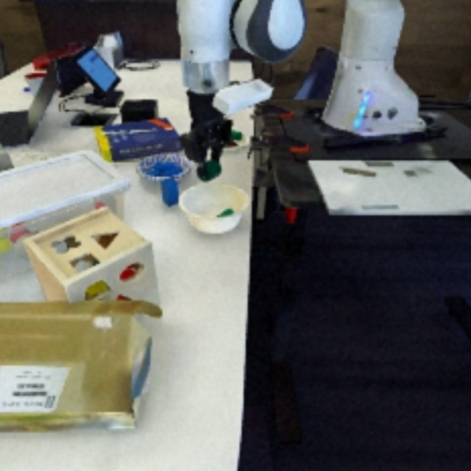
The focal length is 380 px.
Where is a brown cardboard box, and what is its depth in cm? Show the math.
Pixel: (23, 352)
Opposite edges: (38, 302), (40, 432)
Span in the image = √((40 − 38)² + (432 − 302)²) = 130 px
Real span ≈ 16.3 cm
Depth = focal length × real span / span in the image = 380 × 16.3 / 130 = 47.6 cm
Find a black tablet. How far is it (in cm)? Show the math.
Pixel: (88, 63)
Opposite edges: (86, 47), (108, 105)
Span in the image = √((108 − 86)² + (105 − 47)²) = 62 px
Real span ≈ 24.4 cm
Depth = focal length × real span / span in the image = 380 × 24.4 / 62 = 149.5 cm
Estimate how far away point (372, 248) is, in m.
2.003
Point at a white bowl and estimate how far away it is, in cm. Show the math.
Pixel: (208, 206)
Opposite edges: (181, 208), (247, 208)
Span in the image = 247 − 181 = 66 px
Real span ≈ 14.5 cm
Depth = focal length × real span / span in the image = 380 × 14.5 / 66 = 83.5 cm
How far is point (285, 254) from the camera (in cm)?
106.6
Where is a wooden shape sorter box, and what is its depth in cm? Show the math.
Pixel: (122, 244)
Opposite edges: (28, 252), (154, 257)
Span in the image = √((154 − 28)² + (257 − 252)²) = 126 px
Real span ≈ 18.1 cm
Depth = focal length × real span / span in the image = 380 × 18.1 / 126 = 54.6 cm
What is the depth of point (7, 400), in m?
0.461
